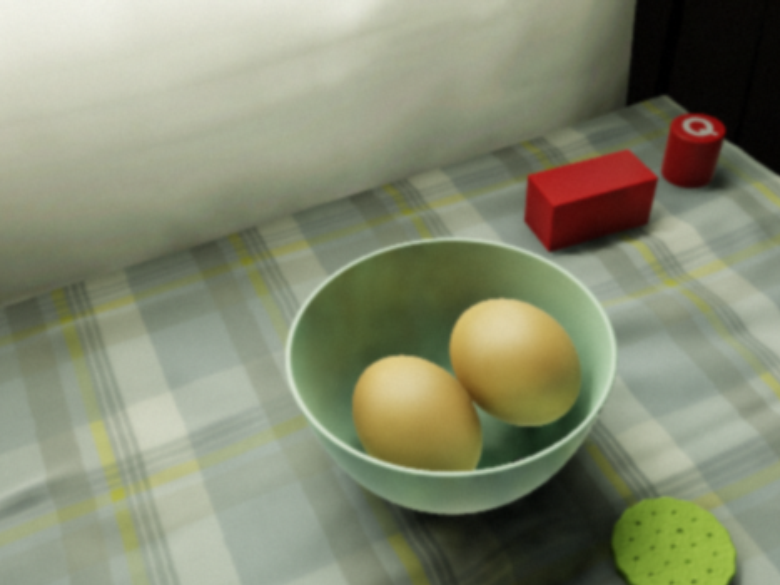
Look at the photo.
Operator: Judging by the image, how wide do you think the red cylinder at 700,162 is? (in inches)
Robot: About 1.1 inches
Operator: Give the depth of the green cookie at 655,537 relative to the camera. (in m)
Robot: About 0.294 meters
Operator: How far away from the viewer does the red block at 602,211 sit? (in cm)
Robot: About 40.3 centimeters
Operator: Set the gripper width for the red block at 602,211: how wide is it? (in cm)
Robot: About 3.9 centimeters
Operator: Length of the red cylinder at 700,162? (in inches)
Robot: About 1.6 inches
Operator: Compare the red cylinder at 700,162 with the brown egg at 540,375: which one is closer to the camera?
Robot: The brown egg
